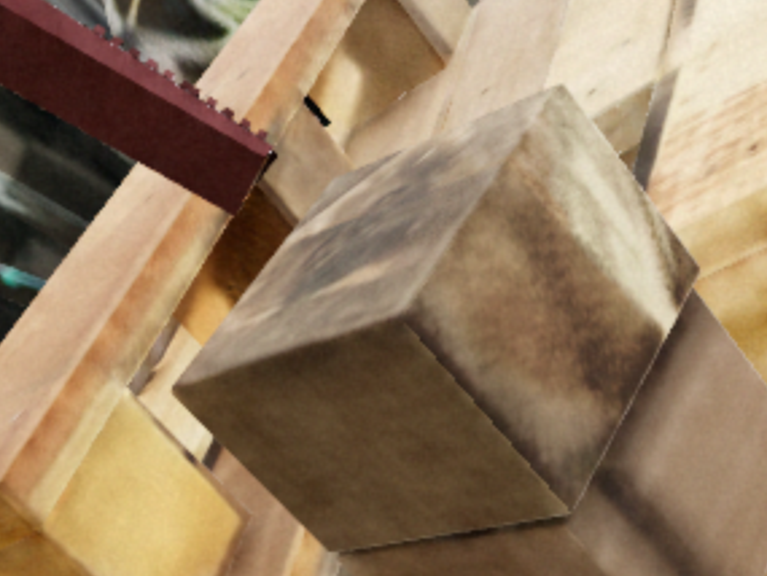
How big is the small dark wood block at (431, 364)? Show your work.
Actual size ≈ 12.0 cm
Opposite edges: (285, 508), (629, 172)
Apparent size = sqrt((629 - 285)^2 + (508 - 172)^2) = 481 px
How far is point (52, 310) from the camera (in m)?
0.617
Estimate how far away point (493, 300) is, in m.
0.347
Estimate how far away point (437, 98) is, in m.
0.858
